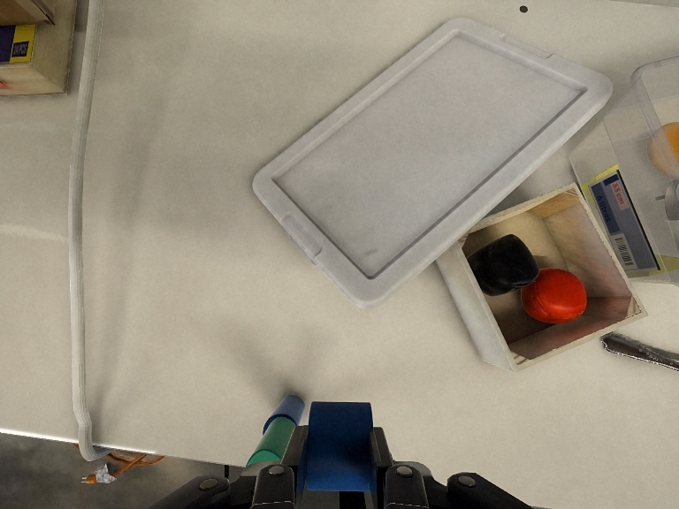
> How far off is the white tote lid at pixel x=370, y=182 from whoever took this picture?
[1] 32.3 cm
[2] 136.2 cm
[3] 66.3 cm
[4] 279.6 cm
[1] 32.3 cm
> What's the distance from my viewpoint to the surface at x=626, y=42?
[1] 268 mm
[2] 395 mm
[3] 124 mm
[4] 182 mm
[2] 395 mm
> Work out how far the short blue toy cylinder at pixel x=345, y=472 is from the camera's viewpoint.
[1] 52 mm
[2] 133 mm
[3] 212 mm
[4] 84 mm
[2] 133 mm
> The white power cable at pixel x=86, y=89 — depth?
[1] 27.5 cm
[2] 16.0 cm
[1] 27.5 cm
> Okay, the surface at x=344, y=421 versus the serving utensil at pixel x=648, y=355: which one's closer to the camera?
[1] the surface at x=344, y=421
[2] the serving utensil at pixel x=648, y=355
[1] the surface at x=344, y=421
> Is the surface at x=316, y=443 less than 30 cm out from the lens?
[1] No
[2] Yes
[2] Yes
